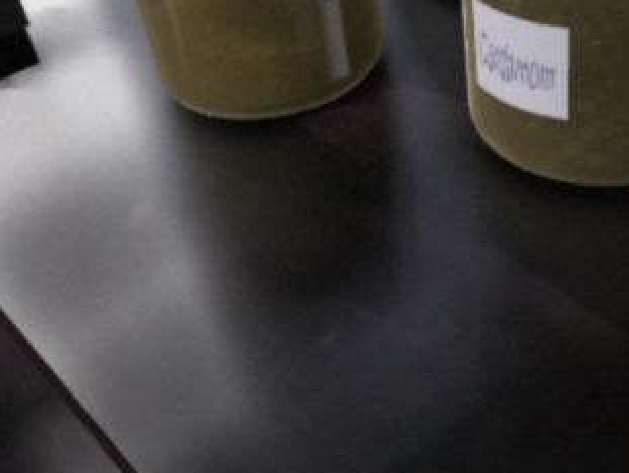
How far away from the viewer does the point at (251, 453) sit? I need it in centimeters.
~22.4 cm.
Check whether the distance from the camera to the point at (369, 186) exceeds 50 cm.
No.
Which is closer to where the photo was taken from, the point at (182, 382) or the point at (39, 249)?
The point at (182, 382).
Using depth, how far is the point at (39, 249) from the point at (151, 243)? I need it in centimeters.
~3.6 cm.
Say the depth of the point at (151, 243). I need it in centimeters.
~29.2 cm.
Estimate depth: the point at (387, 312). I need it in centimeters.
~25.1 cm.
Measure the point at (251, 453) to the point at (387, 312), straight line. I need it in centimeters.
~5.4 cm.
